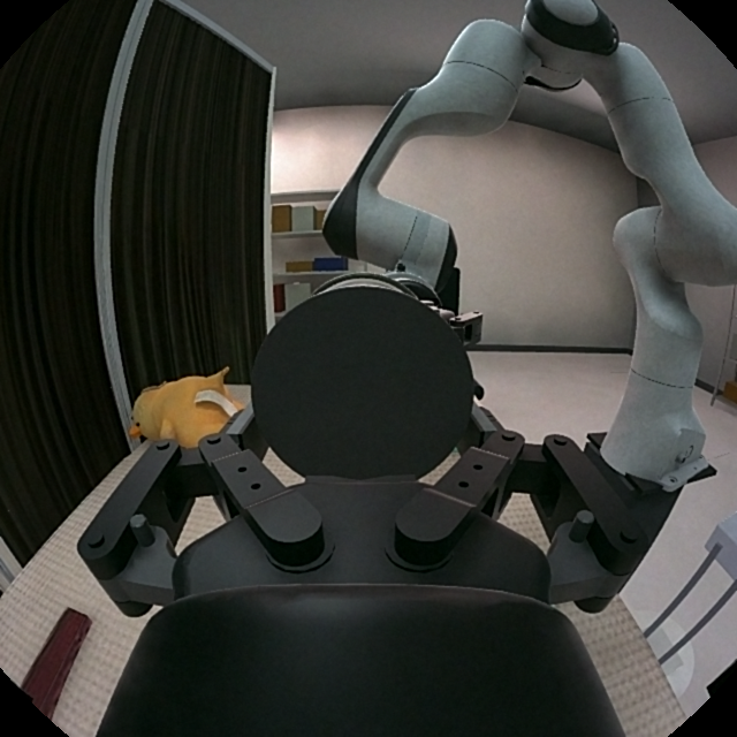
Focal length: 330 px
Estimate the camera's range to the spot at pixel column 557, row 465. A rough figure will do.
about 9 centimetres
How far from the spot at pixel column 342, row 346 is the spot at pixel column 557, row 465? A rough figure will do.
about 8 centimetres
If I'm looking through this camera, how far away is the spot at pixel column 334, row 621? A rough figure will do.
about 2 centimetres
Would you say the spot at pixel column 384, row 257 or the spot at pixel column 336, row 542 is farther from the camera?
the spot at pixel column 384, row 257
Is the separation between the spot at pixel column 504, row 96 and the camera under 18 centimetres? Yes or no?
no
How far into the scene is the spot at pixel column 342, row 346, counting from the camera? A rough figure will do.
about 11 centimetres
how about the spot at pixel column 386, row 428, is it farther than 4.9 centimetres from the camera
Yes or no?
yes
